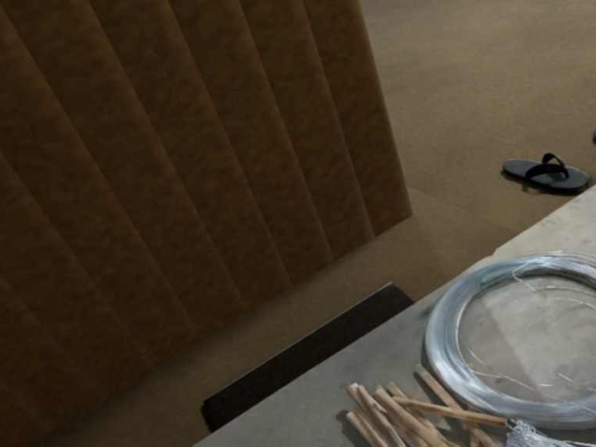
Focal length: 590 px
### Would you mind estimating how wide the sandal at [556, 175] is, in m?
about 0.10 m

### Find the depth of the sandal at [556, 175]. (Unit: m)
about 1.69 m

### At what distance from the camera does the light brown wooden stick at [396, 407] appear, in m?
about 0.98 m

